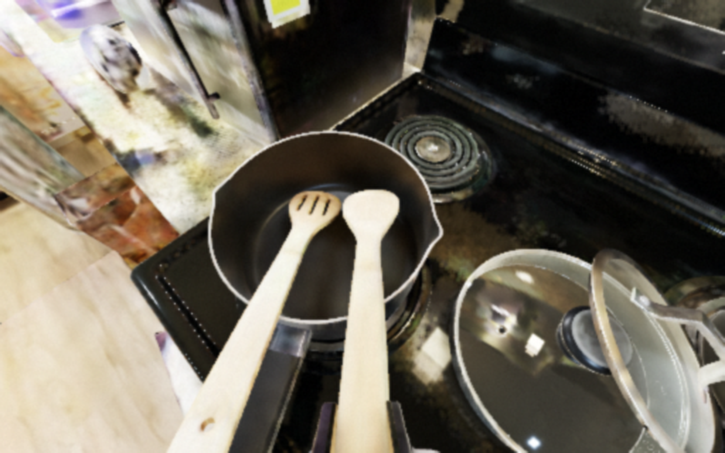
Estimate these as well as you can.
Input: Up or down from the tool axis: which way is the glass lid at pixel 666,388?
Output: down
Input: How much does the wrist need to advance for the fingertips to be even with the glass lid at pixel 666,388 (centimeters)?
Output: 8.5
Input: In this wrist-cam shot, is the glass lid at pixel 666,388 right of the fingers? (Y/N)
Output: Y
